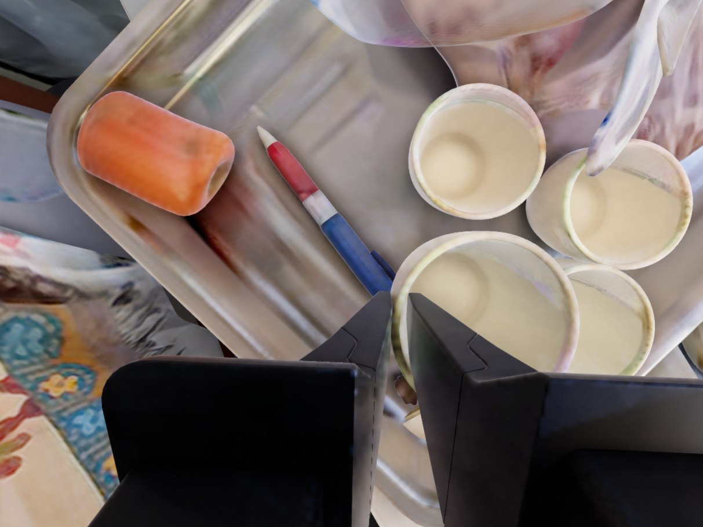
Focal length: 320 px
**Question:** How far should the end effector advance along its axis to be level with the cup @ column 487, row 177, in meters? Leave out the unit.
**Answer:** 0.077

**Question:** How far is the orange cylinder from the end of the gripper fingers, in meters? Leave out the unit.
**Answer:** 0.113

**Question:** need to line the fingers up with the pen, which way, left or right?
**Answer:** left

**Question:** how far till the fingertips are even with the pen
Give it in meters. Leave out the unit.
**Answer:** 0.062

**Question:** How far is the cup @ column 487, row 177 displaced sideways from the gripper fingers, in meters?
**Answer:** right by 0.053

